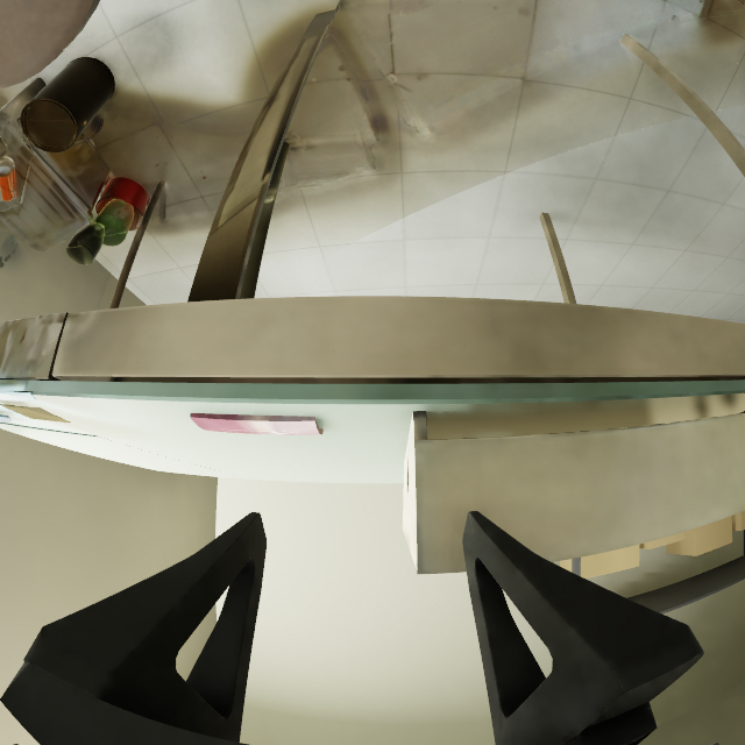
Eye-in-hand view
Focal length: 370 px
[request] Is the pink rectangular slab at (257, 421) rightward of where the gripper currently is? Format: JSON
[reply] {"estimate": false}
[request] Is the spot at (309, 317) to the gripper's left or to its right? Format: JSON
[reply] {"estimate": "left"}
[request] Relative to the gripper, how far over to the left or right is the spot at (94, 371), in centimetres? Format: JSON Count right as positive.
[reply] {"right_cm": -13.9}
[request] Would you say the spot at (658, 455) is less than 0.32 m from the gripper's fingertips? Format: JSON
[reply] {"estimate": true}
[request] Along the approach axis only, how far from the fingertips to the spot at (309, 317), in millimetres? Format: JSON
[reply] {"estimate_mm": 78}
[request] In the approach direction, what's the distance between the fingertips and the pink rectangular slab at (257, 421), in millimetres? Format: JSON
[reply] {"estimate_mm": 67}
